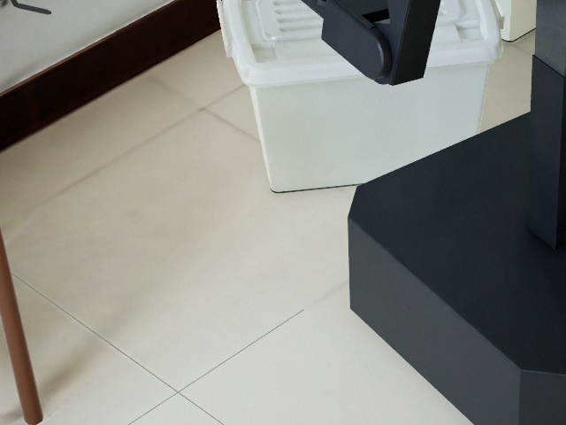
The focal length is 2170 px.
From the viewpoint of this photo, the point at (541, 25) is 3.43 metres away.
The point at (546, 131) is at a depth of 3.53 metres.
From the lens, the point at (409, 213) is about 3.73 metres away.
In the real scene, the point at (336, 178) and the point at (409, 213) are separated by 0.46 metres, point to point.
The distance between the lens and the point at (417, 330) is 3.67 metres.
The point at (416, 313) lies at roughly 3.65 metres from the camera.
